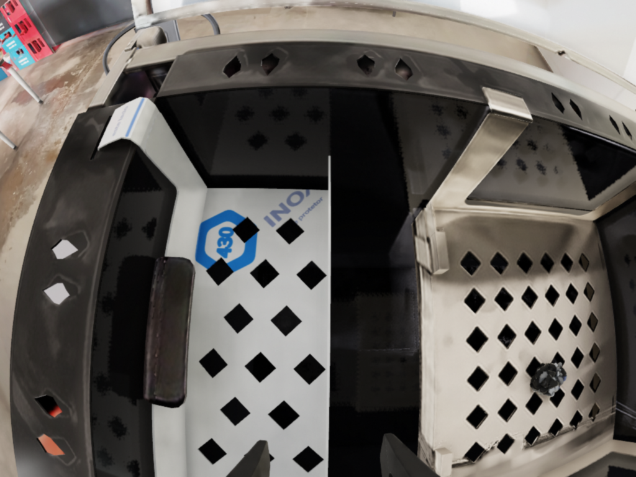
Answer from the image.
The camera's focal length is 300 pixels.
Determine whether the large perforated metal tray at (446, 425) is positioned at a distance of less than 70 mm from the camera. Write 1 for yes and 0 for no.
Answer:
0
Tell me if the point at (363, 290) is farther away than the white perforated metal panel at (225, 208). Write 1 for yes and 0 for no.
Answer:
1
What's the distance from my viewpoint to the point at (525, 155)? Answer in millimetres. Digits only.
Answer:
160
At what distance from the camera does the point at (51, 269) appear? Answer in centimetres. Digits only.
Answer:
9.4
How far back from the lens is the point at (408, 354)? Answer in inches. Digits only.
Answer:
14.8
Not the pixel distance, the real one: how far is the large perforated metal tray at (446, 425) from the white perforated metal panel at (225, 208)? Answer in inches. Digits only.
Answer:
8.6
